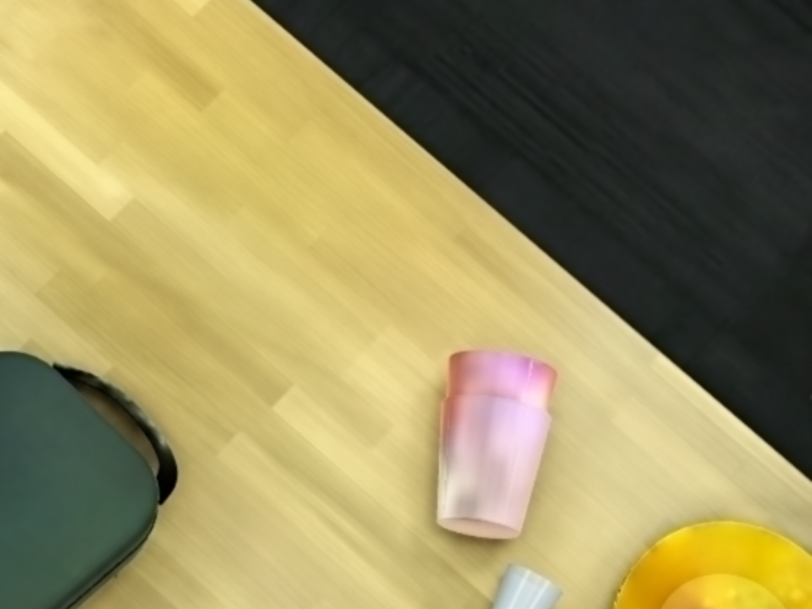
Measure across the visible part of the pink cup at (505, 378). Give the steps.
True span ≈ 7.3 cm
Opposite edges: (447, 371), (554, 385)
Apparent span = sqrt((554 - 447)^2 + (385 - 371)^2) = 108 px
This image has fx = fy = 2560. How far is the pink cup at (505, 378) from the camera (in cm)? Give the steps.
Depth = focal length * true span / apparent span = 2560 * 7.3 / 108 = 173.0 cm
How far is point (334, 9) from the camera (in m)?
2.685
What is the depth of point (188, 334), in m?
1.787
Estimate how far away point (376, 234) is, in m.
1.826
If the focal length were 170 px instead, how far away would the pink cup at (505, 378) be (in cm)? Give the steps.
Depth = focal length * true span / apparent span = 170 * 7.3 / 108 = 11.5 cm
